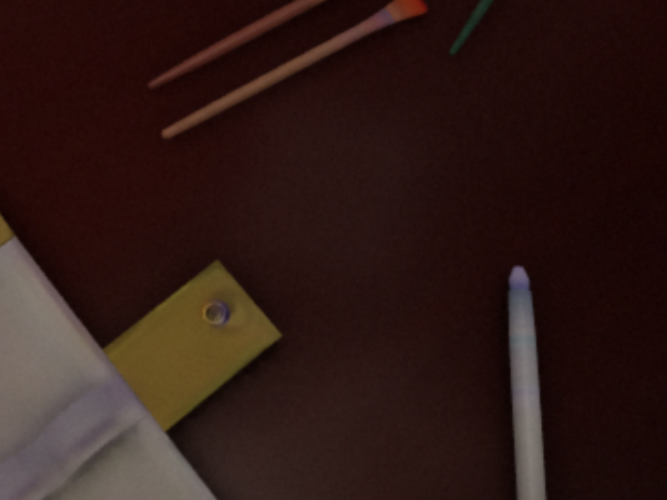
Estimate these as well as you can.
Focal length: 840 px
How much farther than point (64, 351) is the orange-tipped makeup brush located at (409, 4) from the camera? about 5 cm
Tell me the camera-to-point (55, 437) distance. about 23 cm
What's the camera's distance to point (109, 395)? about 24 cm
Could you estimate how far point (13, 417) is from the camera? about 24 cm
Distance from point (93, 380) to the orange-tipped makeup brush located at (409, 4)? about 17 cm
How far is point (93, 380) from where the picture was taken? about 24 cm
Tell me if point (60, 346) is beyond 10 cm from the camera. yes
